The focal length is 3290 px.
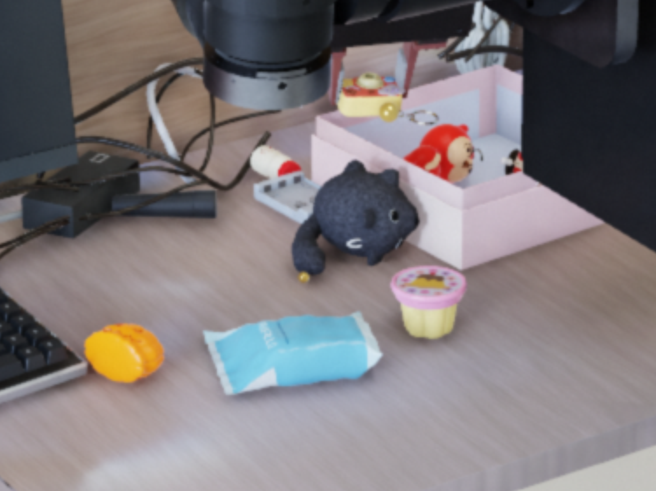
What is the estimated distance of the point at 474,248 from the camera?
101.65 inches

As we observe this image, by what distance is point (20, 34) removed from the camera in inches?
98.49

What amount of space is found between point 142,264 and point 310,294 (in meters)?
0.144

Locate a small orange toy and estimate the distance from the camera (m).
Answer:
(119, 355), 2.398 m

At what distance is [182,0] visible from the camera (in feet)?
6.507

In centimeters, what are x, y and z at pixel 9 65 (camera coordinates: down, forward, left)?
(-13.7, 250.3, 24.2)

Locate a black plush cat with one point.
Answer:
(348, 215)

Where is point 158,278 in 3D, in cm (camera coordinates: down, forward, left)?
(2.6, 257.3, 13.2)

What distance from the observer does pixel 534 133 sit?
2.107 m

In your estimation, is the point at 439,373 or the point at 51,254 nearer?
the point at 439,373

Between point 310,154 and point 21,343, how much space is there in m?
0.473

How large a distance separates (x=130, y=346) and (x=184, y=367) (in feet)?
0.189

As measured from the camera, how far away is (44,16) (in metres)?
2.509

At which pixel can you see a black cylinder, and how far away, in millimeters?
(168, 208), 2667 millimeters

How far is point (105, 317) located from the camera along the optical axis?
8.236ft

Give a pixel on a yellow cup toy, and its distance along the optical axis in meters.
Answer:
[432, 292], 2.451 meters

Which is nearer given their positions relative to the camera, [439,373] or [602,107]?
[602,107]

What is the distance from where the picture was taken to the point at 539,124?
2099mm

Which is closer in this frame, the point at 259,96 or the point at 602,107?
the point at 259,96

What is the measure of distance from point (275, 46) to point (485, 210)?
734 millimetres

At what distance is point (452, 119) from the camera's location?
109.75 inches
